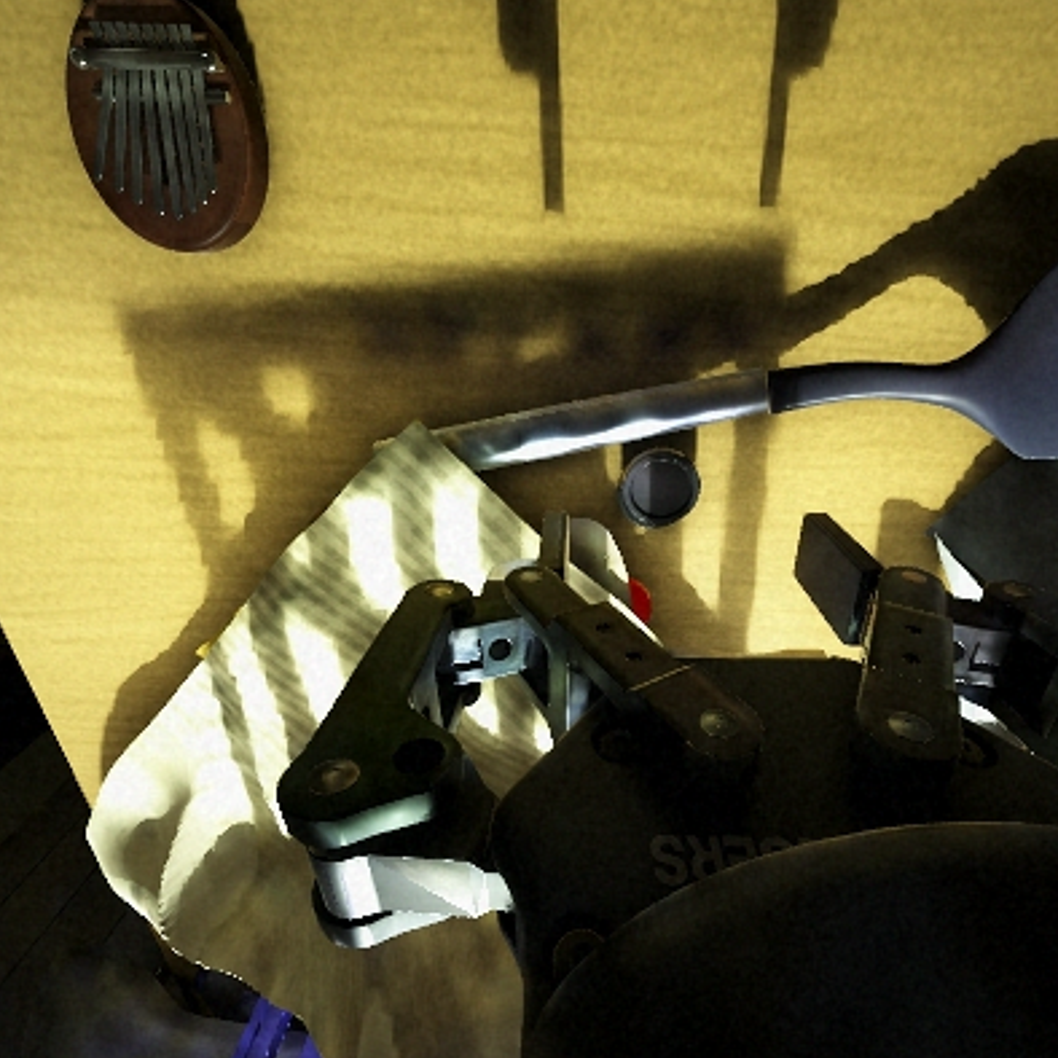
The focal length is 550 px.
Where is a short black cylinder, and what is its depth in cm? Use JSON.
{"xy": [656, 479], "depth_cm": 22.4}
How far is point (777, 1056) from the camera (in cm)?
3.2
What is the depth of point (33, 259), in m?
0.20
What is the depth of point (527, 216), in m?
0.20
